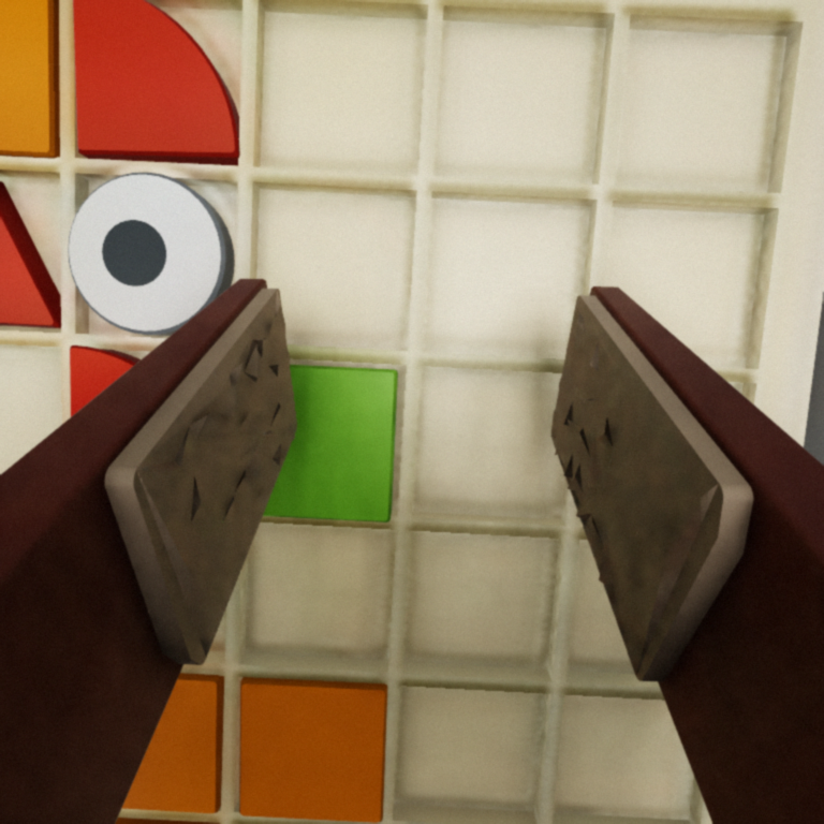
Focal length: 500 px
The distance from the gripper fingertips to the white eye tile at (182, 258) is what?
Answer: roughly 45 mm
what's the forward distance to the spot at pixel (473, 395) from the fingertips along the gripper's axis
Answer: 12 mm in the pointing direction.
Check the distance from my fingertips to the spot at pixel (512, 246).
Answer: I'd put it at 30 mm.
